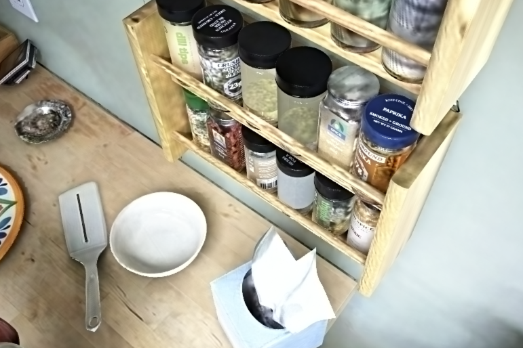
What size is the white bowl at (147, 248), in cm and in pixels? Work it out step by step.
Actual size: about 13.9 cm
Edge pixels: (137, 274), (178, 193)
Apparent size = sqrt((178 - 137)^2 + (274 - 193)^2) = 91 px
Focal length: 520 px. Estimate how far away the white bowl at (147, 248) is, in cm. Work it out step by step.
Depth = focal length * actual size / apparent size = 520 * 13.9 / 91 = 79.4 cm
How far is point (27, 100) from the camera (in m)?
1.00
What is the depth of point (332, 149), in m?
0.49
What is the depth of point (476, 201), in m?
0.52
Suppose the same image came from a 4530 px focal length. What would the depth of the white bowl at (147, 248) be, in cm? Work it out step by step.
Depth = focal length * actual size / apparent size = 4530 * 13.9 / 91 = 691.9 cm
